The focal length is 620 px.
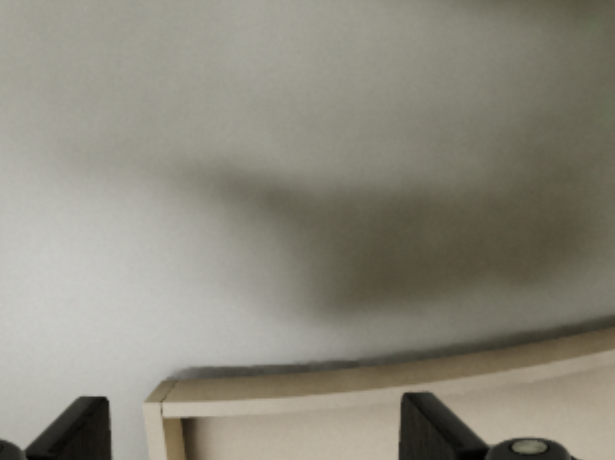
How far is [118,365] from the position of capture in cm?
21.2

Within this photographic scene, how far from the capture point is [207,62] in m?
0.21

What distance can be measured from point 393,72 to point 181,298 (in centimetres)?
10.7

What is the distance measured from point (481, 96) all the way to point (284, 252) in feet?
0.29

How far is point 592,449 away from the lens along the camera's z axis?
208 millimetres

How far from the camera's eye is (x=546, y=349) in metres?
0.20

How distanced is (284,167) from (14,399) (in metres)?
0.14

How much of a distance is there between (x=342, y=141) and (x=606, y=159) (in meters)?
0.10

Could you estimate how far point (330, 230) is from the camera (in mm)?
209

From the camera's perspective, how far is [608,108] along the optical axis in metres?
0.21

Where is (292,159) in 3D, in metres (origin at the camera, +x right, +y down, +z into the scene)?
(-0.005, -0.024, 0.208)

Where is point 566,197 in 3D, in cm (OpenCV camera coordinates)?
(9.3, -0.9, 20.8)

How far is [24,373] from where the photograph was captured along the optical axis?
212 mm

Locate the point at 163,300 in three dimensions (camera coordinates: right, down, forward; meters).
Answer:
(-0.050, 0.025, 0.211)

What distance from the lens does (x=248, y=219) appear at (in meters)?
0.21

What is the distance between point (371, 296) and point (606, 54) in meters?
0.12

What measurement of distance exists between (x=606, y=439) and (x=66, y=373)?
0.20 metres

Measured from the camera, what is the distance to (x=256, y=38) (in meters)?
0.21
